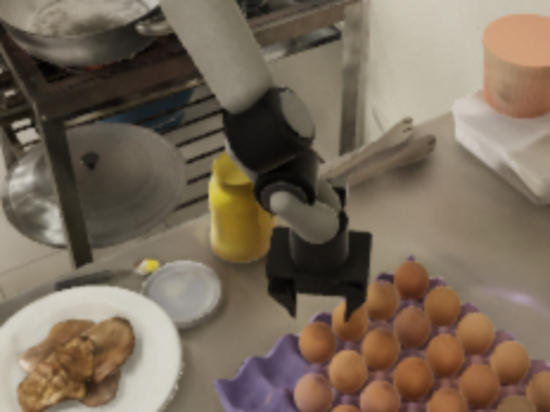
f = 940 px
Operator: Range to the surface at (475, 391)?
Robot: 0.99 m
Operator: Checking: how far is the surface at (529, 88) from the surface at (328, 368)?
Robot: 0.49 m
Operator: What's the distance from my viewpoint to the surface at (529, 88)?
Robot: 1.26 m
